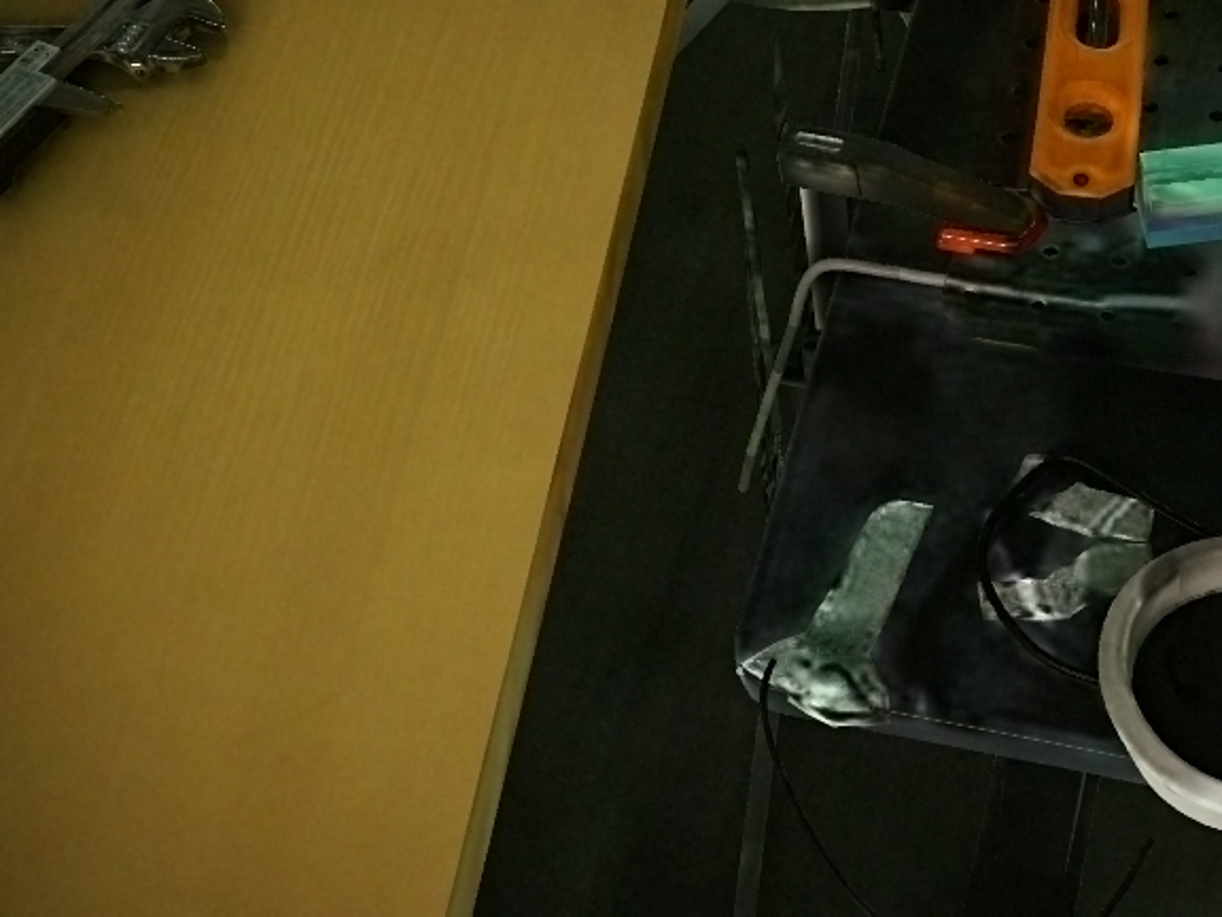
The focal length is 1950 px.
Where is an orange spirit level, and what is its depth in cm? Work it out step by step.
Pixel: (1104, 92)
Edges: (1037, 106), (1141, 115)
Size in the image = sqrt((1141 - 1037)^2 + (115 - 106)^2) = 104 px
Actual size ≈ 3.9 cm
Depth = focal length * actual size / size in the image = 1950 * 3.9 / 104 = 73.1 cm
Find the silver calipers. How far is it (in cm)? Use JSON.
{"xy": [43, 85], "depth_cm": 75.1}
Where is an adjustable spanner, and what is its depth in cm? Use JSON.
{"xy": [160, 41], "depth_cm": 76.7}
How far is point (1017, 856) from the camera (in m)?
1.507
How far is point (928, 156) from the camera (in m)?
0.769
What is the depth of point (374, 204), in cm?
73.0
